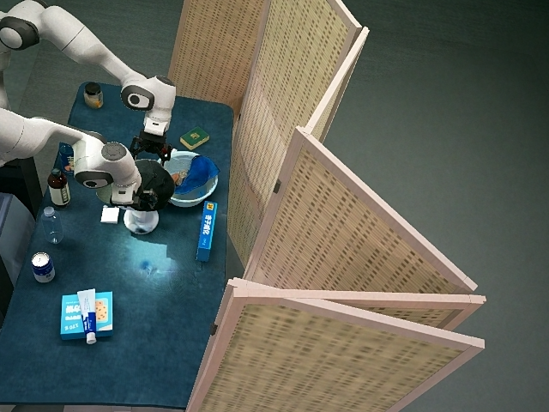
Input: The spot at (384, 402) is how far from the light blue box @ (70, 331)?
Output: 1.04 meters
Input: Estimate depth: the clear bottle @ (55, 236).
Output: 1.94 meters
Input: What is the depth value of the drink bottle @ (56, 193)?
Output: 1.98 meters
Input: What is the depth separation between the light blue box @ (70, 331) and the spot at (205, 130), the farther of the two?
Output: 0.69 meters
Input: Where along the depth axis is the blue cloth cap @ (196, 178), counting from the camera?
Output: 2.20 meters
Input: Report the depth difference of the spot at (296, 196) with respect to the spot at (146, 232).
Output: -0.72 meters
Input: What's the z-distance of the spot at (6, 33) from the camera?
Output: 1.63 meters
